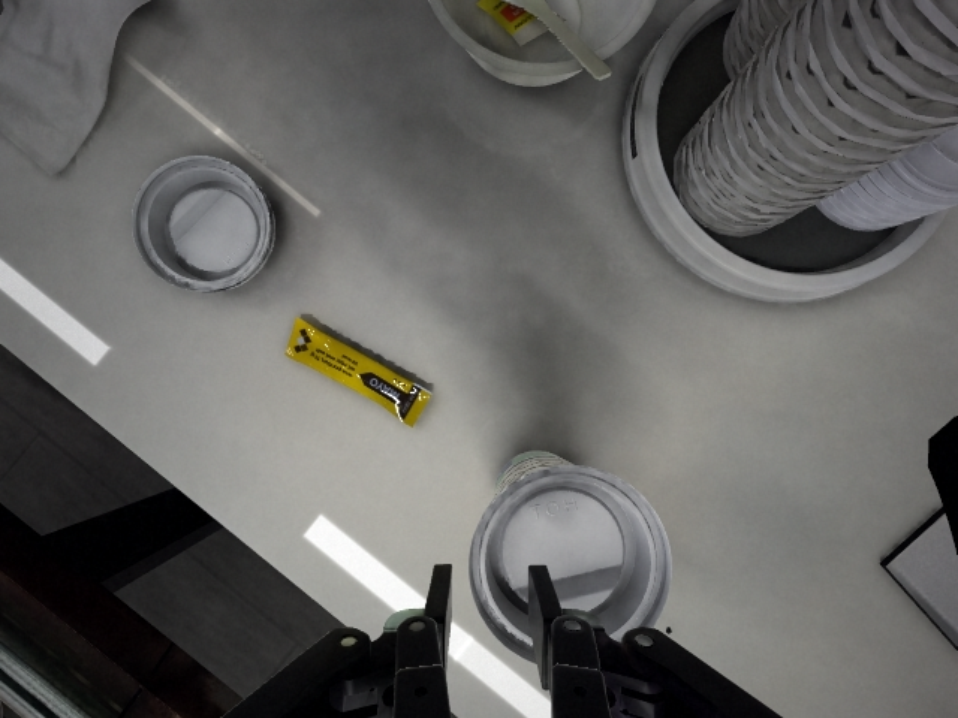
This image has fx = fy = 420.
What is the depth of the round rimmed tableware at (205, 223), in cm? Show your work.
Real span ≈ 9.1 cm
Opposite edges: (131, 223), (270, 223)
Span in pixels = 270 − 131 = 139 px
Depth = focal length × real span / span in pixels = 420 × 9.1 / 139 = 27.5 cm
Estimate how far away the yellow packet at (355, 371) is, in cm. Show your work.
Real span ≈ 11.0 cm
Opposite edges: (290, 335), (421, 409)
Span in pixels = √((421 − 290)² + (409 − 335)²) = 150 px
Depth = focal length × real span / span in pixels = 420 × 11.0 / 150 = 30.8 cm
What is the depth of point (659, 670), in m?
0.10
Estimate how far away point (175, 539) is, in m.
0.62
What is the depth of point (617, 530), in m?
0.20
